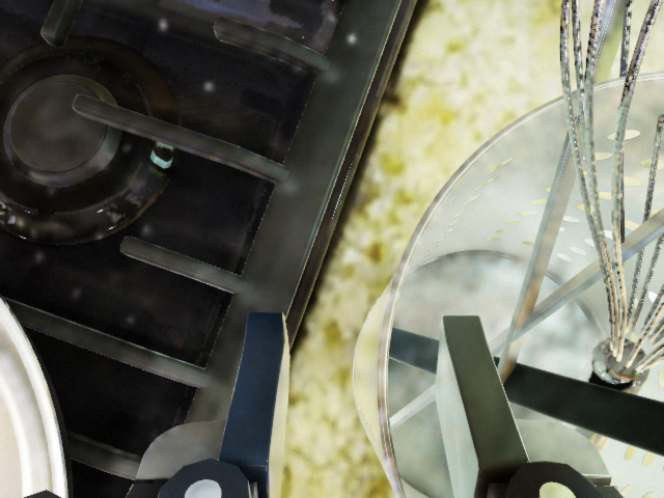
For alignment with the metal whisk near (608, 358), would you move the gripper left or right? For the metal whisk near (608, 358), it's right.
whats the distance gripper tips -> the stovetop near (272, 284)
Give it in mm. approx 156 mm
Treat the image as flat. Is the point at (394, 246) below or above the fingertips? The point at (394, 246) appears above the fingertips in the image.
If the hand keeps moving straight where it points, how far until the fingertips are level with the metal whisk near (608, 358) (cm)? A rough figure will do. It's 4 cm.
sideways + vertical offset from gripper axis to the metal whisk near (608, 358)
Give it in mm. The gripper should go 74 mm right and 34 mm down.
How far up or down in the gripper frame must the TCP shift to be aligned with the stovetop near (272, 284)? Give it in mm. Move the gripper 68 mm down.
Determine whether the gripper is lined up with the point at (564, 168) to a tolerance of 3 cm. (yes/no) No.
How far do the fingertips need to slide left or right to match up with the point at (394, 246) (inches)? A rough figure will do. 1 in right, roughly.
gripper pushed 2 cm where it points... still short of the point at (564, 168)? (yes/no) Yes.
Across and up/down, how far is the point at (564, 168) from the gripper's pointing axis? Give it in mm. The alignment correction needed for the point at (564, 168) in the gripper's frame is 48 mm right and 27 mm up.
